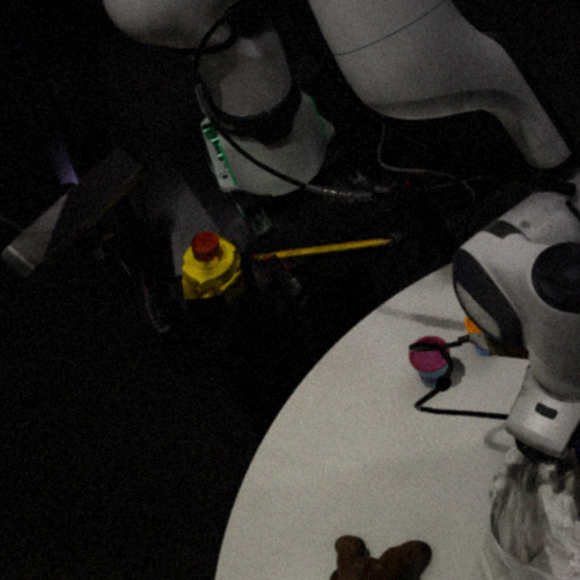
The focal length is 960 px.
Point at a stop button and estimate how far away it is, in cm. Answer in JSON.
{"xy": [202, 273], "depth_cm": 124.8}
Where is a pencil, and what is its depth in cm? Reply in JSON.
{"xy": [378, 240], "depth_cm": 131.6}
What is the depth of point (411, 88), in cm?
78.6
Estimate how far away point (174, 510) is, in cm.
197.5
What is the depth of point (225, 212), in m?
1.399
